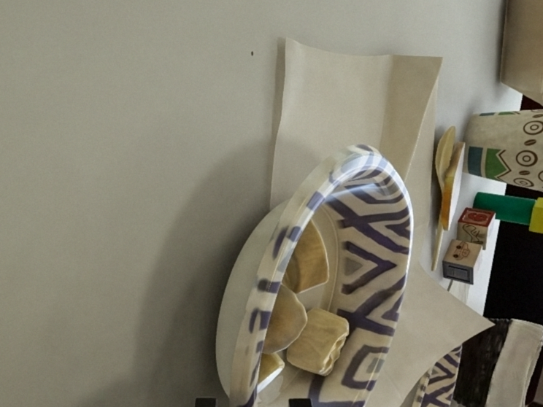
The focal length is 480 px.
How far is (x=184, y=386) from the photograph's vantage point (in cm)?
18.2

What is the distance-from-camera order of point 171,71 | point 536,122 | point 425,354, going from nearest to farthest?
point 171,71, point 425,354, point 536,122

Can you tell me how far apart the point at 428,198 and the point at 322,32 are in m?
0.221

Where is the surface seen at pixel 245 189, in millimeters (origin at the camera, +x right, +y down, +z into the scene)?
(-11, -5, 194)

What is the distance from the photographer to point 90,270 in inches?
5.40

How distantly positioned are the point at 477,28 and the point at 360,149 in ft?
1.027

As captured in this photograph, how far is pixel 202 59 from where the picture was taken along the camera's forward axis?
162mm

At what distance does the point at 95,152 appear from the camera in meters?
0.133

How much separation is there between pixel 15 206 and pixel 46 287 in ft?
0.081

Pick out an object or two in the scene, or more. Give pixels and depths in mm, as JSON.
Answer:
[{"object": "letter block", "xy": [466, 268], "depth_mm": 483}, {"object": "patterned paper cup", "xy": [510, 153], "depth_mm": 439}, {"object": "spoon", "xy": [447, 150], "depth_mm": 414}]

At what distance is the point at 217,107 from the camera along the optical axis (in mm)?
172

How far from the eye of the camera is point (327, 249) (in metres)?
0.256

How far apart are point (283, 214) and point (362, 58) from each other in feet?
0.442

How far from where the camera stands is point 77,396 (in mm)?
140

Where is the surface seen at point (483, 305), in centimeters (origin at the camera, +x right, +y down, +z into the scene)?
(34.4, 16.7, 78.7)

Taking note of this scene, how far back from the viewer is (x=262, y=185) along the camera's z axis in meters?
0.204

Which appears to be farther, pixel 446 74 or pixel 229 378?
pixel 446 74

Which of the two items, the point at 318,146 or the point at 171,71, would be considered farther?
the point at 318,146
